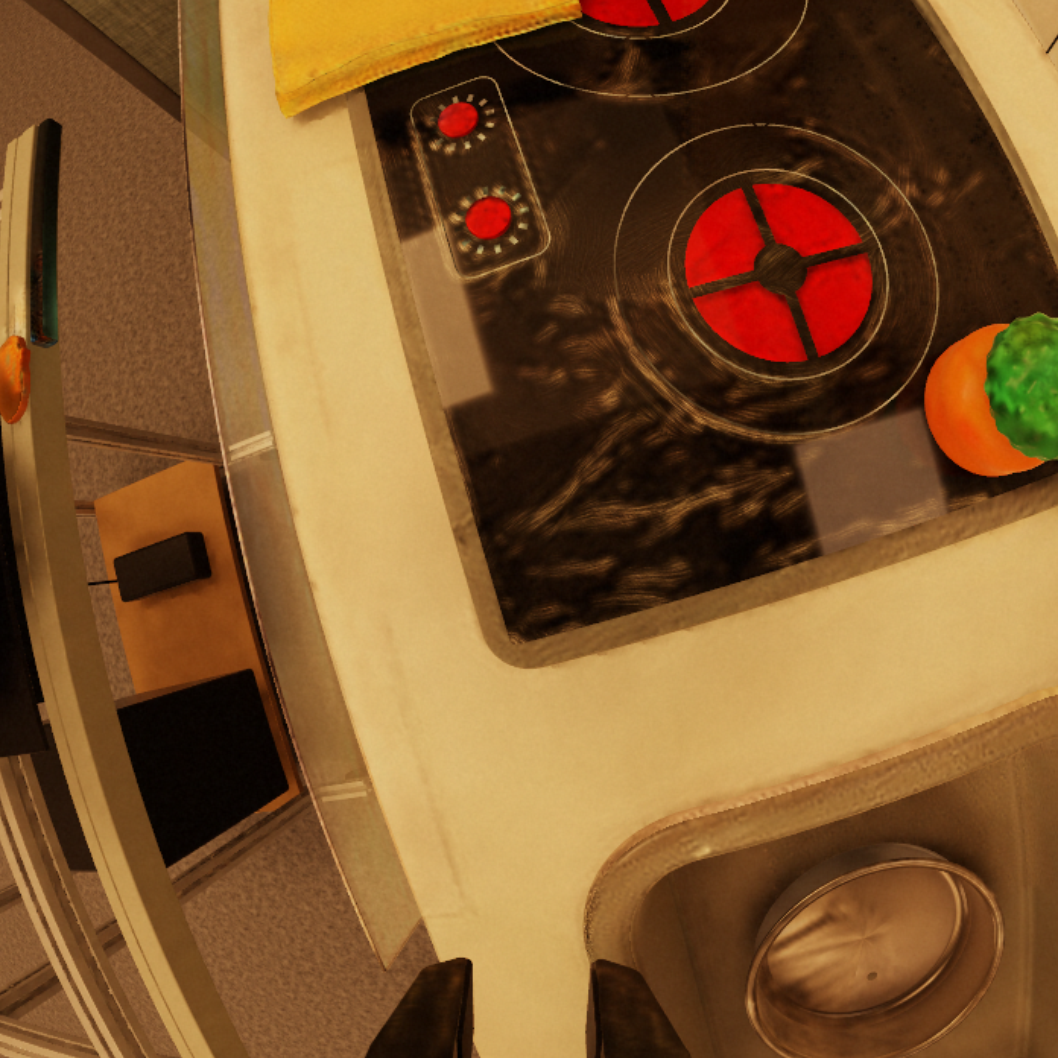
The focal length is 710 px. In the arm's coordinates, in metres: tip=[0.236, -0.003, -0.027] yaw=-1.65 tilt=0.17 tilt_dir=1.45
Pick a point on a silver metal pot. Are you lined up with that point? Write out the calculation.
Silver metal pot: pixel (921, 966)
Spot straight below the gripper: (559, 893)
Error right in the picture ≈ 0.140 m
Error up in the picture ≈ -0.073 m
Picture right, in the arm's axes = (cos(yaw), sin(yaw)) = (cos(-1.65), sin(-1.65)) = (-0.079, -0.997)
Picture up, in the arm's axes = (-sin(yaw), cos(yaw)) = (0.997, -0.079)
Move = error right × picture right + error up × picture up = 0.140 × (-0.079, -0.997) + (-0.073) × (0.997, -0.079) = (-0.084, -0.134) m
Target = tip + move = (0.236, -0.003) + (-0.084, -0.134) = (0.152, -0.137) m
Distance to move = √((-0.084)² + (-0.134)²) = 0.158 m
Lined up (within 0.02 m)? 0.158 ≥ 0.02, so no
